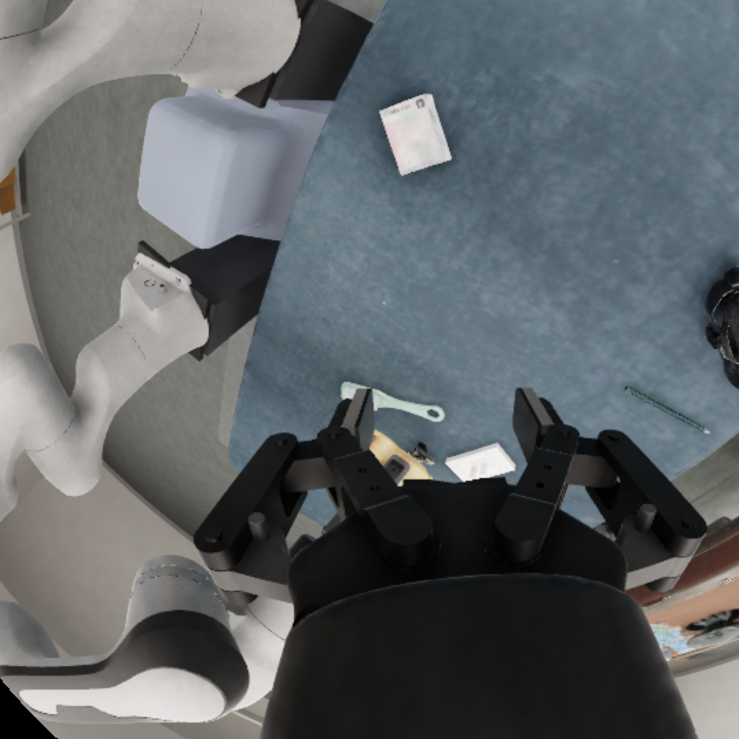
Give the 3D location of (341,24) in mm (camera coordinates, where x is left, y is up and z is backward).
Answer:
(56, 431, -336)

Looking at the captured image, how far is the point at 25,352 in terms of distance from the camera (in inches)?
14.16

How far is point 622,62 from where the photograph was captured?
20.8 centimetres

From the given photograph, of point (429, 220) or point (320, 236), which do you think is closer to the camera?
point (429, 220)

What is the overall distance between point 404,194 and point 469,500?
366 mm

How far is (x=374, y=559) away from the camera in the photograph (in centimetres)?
8.2

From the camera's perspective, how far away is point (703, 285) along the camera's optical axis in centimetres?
29.2

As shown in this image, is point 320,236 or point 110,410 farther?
point 110,410

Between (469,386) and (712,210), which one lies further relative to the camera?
(469,386)

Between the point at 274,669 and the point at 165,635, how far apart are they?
14.6 centimetres

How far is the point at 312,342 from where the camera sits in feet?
1.871

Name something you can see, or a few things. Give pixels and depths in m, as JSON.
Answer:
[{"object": "white rectangular plate", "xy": [492, 460], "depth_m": 0.559}, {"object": "small rectangular pack", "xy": [414, 116], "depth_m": 0.306}, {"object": "black strap", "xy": [735, 350], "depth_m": 0.305}]

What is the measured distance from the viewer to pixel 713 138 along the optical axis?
0.668 ft

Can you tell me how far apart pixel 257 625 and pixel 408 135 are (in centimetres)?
49.1

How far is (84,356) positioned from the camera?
473 millimetres

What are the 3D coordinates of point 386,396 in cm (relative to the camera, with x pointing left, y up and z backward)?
(-2.6, -4.0, -56.9)

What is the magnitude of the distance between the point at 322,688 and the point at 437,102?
1.371ft

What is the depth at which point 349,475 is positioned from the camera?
0.104 m
